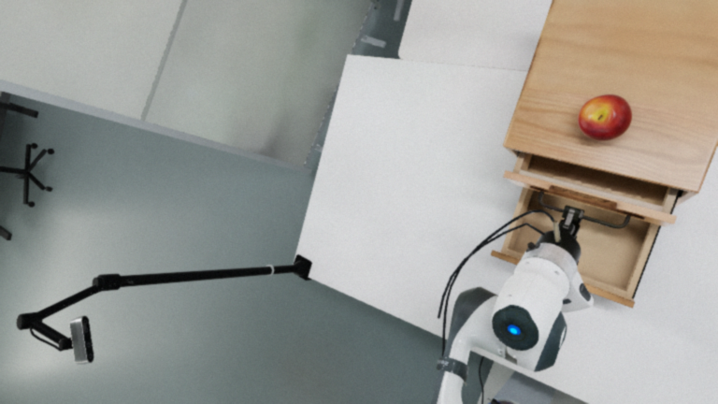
Operator: Which has more distance from the camera: the red apple at 603,116 or the spot at pixel 180,86?
Robot: The spot at pixel 180,86
Operator: Which has more distance from the camera: the spot at pixel 703,242 or the spot at pixel 449,272?
Robot: The spot at pixel 449,272
Operator: Which has more distance from the camera: the spot at pixel 486,395 or the spot at pixel 283,141?
Robot: The spot at pixel 283,141
Operator: Which has more distance from the camera: the spot at pixel 544,196 or the spot at pixel 360,11?
Robot: The spot at pixel 360,11
Operator: Length of the straight line joining the spot at pixel 449,272 and the red apple at 603,116?
Robot: 0.65 m
Operator: Work out how far the spot at pixel 360,11 is from the spot at pixel 544,196.
Robot: 1.58 m
Operator: Using depth, how far is the spot at pixel 703,242 from the spot at pixel 283,141?
Robot: 1.75 m
